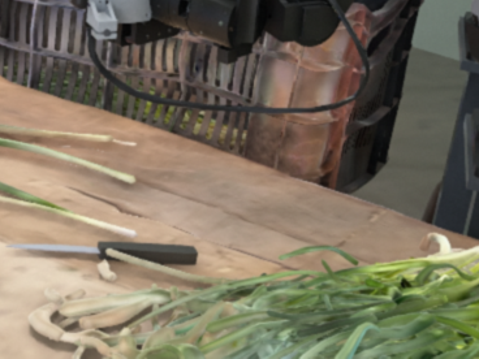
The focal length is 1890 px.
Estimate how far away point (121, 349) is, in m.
1.501
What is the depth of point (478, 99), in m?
2.367
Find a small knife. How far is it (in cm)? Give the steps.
Position in the image: (180, 259)
Edges: (10, 244), (197, 255)
Span in the image = sqrt((197 - 10)**2 + (255 - 244)**2) = 187 px
Actual span ~ 16.9 cm
Depth = focal length * actual span / span in the image = 1890 * 16.9 / 187 = 170.8 cm
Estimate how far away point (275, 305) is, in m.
1.568
